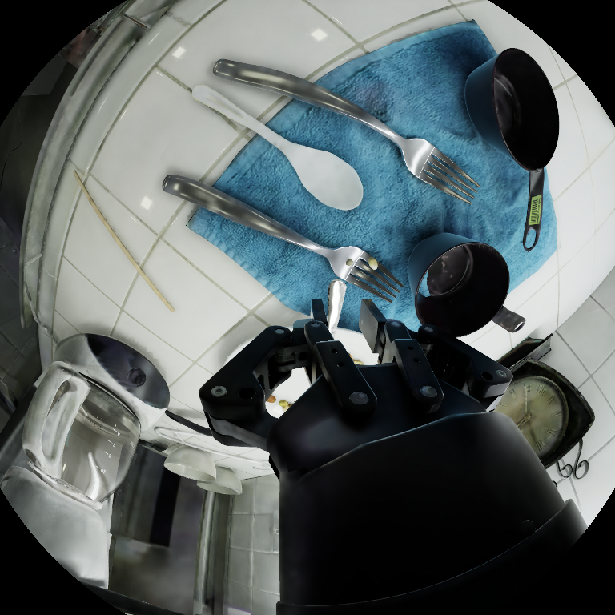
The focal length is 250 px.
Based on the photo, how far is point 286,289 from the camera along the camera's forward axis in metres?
0.206

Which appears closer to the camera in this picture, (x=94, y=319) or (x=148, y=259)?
(x=148, y=259)

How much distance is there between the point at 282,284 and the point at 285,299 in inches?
0.61

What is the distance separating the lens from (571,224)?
0.167 metres

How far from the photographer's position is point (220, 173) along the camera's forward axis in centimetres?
15.6

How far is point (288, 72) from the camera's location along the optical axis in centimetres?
11.3

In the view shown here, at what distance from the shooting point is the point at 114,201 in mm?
156

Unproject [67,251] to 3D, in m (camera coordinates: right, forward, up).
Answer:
(-0.266, 0.174, 0.063)

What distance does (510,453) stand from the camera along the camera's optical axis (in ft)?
0.094

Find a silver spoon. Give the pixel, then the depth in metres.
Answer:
(336,289), 0.182 metres

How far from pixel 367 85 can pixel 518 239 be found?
207mm

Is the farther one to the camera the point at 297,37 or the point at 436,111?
the point at 436,111

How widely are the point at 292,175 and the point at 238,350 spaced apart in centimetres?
16.3

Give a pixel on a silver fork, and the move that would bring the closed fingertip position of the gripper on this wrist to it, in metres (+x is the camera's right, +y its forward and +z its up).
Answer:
[301, 88], offset (-0.027, -0.061, 0.141)

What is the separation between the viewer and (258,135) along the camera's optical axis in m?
0.140

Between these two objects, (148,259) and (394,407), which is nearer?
(394,407)

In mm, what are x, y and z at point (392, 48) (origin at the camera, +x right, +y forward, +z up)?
(60, 96, 183)

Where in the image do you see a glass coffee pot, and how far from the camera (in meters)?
[60,435], 0.134 meters

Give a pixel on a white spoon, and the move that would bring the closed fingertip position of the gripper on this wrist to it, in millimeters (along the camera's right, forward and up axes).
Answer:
(323, 177), offset (-12, -15, 96)

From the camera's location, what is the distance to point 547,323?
0.264 metres

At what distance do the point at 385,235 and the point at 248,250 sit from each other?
0.357ft
